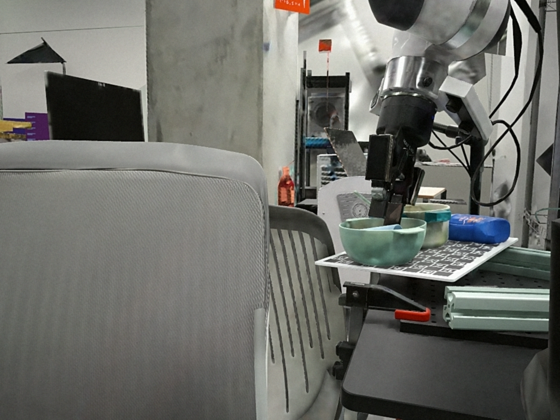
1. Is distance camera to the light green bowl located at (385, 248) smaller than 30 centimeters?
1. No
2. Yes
1.
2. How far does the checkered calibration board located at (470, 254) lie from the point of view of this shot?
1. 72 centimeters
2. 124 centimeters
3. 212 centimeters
1.
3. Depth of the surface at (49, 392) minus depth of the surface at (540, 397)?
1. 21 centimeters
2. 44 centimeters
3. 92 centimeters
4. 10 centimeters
2.
